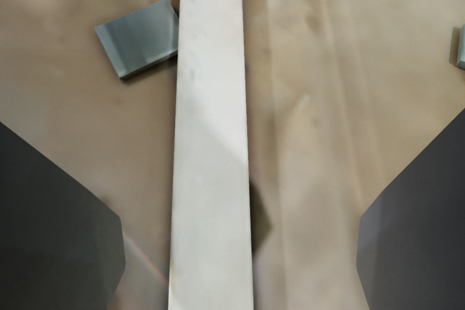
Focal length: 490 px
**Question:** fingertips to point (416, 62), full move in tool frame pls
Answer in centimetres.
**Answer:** Shift 5.6 centimetres right, 2.1 centimetres up and 7.6 centimetres forward.

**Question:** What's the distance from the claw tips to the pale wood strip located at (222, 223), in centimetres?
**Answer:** It measures 3.2 centimetres.

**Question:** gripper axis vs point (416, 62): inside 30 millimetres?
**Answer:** nope

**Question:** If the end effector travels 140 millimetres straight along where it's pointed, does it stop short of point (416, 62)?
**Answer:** nope

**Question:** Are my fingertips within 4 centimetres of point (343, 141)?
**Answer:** nope

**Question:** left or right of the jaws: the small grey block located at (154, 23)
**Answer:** Pretty sure it's left.

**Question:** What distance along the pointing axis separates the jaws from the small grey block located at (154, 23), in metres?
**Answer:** About 0.084 metres, forward only.

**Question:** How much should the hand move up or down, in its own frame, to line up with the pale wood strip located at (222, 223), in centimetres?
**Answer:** You'd move 1.2 centimetres down.

